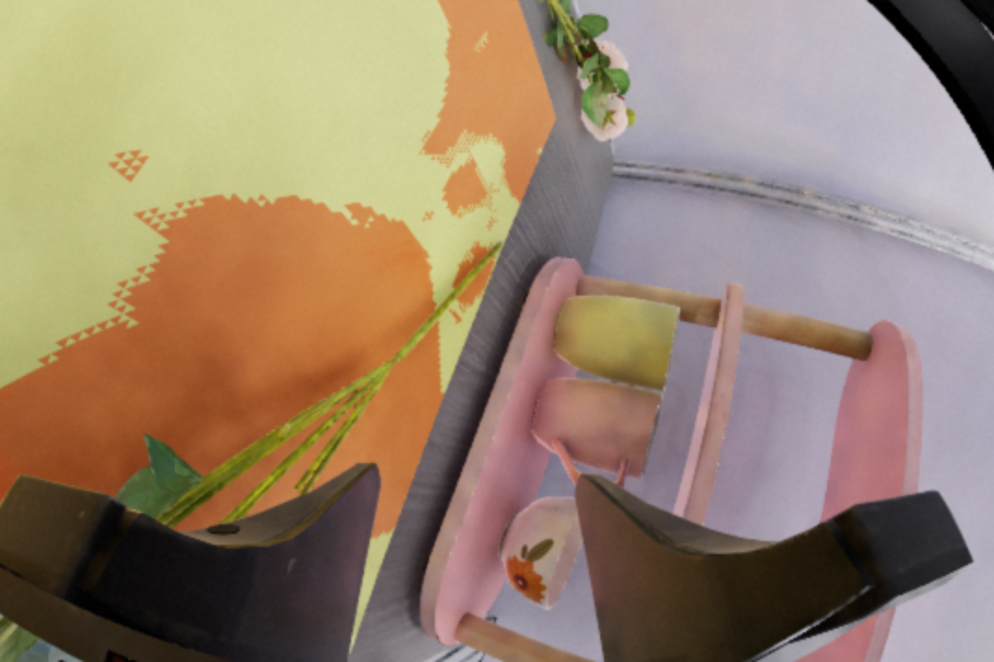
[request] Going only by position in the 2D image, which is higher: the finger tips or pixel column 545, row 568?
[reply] The finger tips.
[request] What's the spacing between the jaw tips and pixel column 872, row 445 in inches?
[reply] 14.7
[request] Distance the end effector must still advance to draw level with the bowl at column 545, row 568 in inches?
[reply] 2.6
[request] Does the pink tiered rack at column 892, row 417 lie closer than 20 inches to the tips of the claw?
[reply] Yes.
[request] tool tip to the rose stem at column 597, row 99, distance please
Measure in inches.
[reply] 17.6
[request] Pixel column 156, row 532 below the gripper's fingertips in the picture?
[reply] Yes.
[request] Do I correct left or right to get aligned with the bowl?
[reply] right
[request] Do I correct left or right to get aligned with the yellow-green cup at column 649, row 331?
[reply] right
